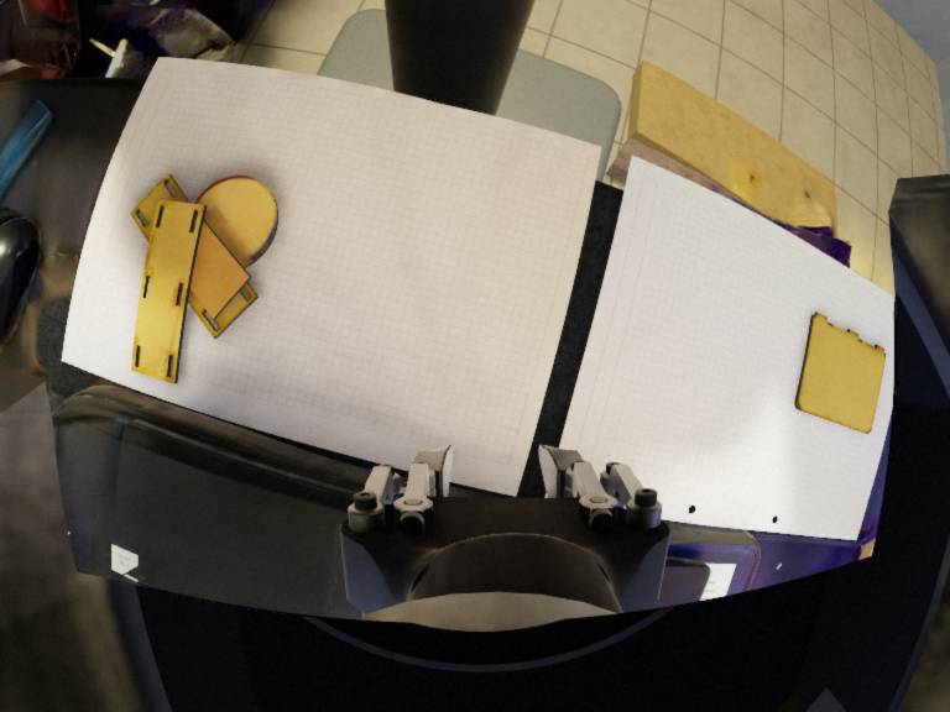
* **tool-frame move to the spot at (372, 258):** 6.6 centimeters left / 10.0 centimeters up / 2.1 centimeters forward
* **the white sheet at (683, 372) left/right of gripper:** right
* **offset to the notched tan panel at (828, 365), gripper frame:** 24.7 centimeters right / 3.7 centimeters up / 5.0 centimeters forward
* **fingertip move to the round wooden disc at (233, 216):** 14.5 centimeters left / 12.6 centimeters up / 0.5 centimeters forward
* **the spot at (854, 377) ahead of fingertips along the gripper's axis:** 5.4 centimeters
